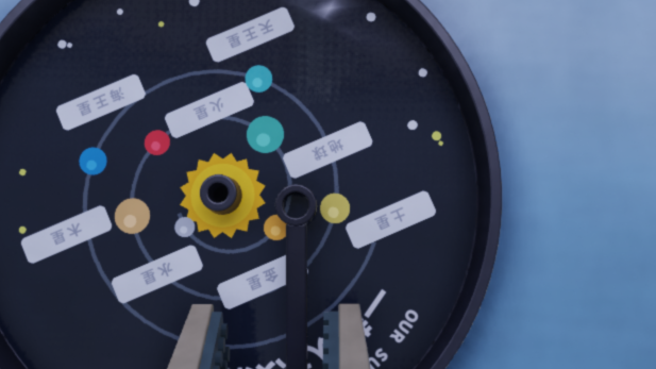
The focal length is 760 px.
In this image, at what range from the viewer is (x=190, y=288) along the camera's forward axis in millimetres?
177

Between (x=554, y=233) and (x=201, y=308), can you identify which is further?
(x=554, y=233)

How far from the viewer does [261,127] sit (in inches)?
7.09

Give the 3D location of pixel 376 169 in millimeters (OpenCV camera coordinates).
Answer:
(12, -4, 179)

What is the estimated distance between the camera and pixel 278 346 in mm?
175

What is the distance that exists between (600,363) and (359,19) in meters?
0.099

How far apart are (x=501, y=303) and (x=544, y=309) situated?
0.010m

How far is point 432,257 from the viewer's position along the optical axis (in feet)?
0.579

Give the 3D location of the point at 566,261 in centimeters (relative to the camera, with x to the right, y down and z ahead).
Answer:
(5.7, 1.8, 18.1)

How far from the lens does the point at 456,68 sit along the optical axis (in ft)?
0.569

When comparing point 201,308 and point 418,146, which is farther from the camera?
point 418,146

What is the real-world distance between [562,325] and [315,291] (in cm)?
5.9

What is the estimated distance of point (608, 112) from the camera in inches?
7.25

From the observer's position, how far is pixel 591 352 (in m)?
0.178

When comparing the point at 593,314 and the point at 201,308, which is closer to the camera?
the point at 201,308

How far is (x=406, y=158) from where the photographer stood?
0.179 m

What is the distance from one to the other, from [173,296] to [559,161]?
9.7cm
